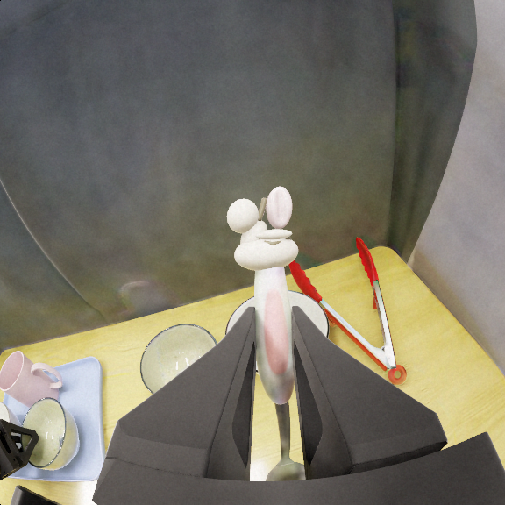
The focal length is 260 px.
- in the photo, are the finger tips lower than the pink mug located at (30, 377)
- No.
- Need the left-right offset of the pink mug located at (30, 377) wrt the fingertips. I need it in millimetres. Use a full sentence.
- The left-right offset of the pink mug located at (30, 377) with respect to the end effector is 389mm left.
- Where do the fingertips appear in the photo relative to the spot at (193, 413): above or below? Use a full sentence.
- In the photo, the fingertips are above the spot at (193, 413).
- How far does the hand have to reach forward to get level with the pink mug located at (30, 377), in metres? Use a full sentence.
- The pink mug located at (30, 377) lies ahead of the gripper tips, along the gripper axis, by 0.048m.
